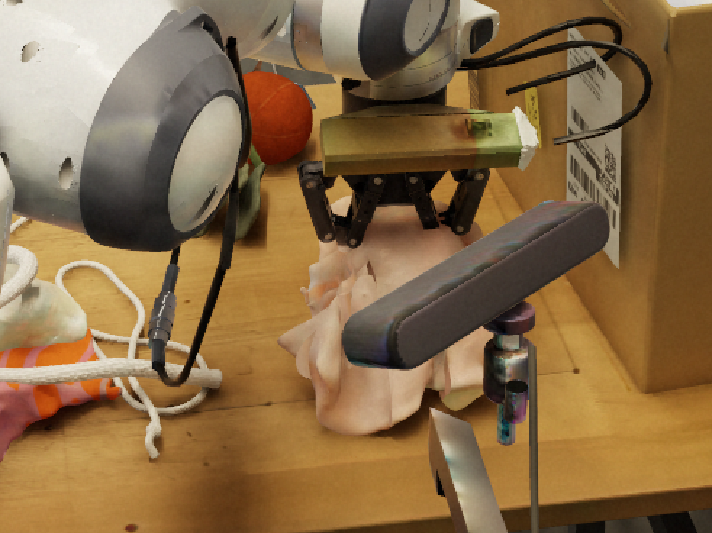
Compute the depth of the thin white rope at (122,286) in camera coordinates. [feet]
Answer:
5.7 feet
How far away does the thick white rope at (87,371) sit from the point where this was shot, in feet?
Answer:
5.2 feet
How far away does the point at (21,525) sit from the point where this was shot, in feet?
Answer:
4.9 feet
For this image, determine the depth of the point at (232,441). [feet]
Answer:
5.2 feet
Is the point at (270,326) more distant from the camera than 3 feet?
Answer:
yes
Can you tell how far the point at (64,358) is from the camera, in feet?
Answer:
5.3 feet
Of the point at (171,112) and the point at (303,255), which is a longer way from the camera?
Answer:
the point at (303,255)
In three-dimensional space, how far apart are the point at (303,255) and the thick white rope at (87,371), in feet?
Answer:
0.9 feet
